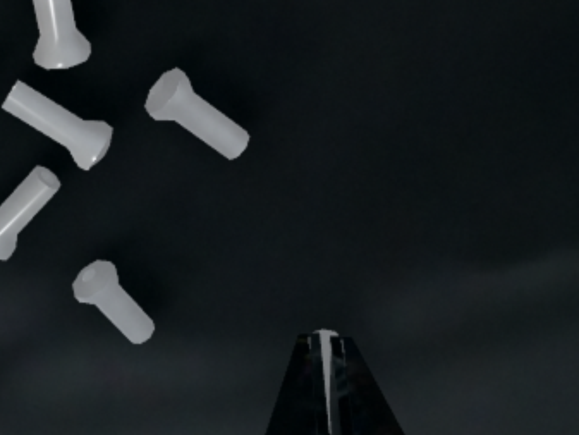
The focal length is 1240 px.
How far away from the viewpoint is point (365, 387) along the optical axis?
12.8 centimetres

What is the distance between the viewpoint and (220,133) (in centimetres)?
13.8

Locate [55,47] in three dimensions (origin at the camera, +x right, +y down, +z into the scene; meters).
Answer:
(-0.024, -0.018, 0.129)

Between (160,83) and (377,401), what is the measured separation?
0.042m

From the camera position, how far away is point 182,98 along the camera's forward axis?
133 mm

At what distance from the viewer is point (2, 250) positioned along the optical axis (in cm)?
14.5

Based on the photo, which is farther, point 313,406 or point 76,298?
point 76,298

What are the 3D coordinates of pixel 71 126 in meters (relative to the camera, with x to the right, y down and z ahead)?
(-0.024, -0.010, 0.137)

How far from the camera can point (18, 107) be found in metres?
0.135

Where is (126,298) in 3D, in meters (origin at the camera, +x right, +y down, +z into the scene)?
(-0.020, 0.010, 0.154)

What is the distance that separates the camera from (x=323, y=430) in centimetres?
12.1

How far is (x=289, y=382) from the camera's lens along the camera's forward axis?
129mm

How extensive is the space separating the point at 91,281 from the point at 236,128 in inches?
1.08

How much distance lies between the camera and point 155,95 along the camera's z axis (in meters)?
0.134

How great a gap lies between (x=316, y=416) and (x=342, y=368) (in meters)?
0.010

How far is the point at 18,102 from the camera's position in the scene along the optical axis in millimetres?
135
